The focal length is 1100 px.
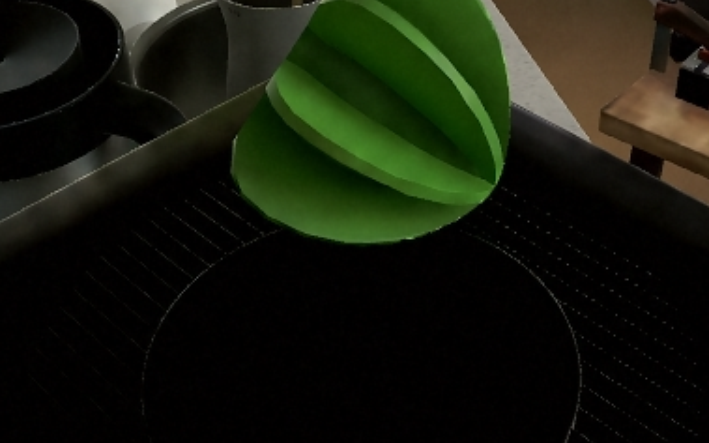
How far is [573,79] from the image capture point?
2.408 m

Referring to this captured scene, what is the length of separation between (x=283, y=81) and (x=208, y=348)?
50 millimetres

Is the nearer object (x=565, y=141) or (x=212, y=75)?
(x=565, y=141)

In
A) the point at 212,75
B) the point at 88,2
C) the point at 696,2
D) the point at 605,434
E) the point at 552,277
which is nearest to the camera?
the point at 605,434

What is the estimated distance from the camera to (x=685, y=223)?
0.218m

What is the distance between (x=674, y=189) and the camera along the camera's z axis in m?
0.230

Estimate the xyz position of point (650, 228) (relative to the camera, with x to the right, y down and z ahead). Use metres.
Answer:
(0.059, 0.001, 0.216)

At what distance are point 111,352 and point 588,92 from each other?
2259 millimetres

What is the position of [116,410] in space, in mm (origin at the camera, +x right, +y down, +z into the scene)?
(-41, 33, 192)

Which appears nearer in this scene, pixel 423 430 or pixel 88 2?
pixel 423 430

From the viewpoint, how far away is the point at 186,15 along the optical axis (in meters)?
0.741

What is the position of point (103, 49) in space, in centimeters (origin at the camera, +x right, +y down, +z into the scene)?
(-14.0, -9.6, 62.8)

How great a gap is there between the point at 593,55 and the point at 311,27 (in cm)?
237.0

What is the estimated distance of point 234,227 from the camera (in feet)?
0.740

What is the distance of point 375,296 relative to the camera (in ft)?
0.671

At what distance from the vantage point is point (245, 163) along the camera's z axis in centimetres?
19.5

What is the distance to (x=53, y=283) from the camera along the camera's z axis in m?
0.211

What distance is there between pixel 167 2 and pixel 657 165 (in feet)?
1.980

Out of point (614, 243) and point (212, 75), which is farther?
point (212, 75)

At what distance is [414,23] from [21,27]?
446 mm

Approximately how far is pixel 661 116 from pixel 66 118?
0.699 metres

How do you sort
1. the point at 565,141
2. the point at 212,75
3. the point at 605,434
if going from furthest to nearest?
the point at 212,75
the point at 565,141
the point at 605,434

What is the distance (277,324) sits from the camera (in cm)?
20.1
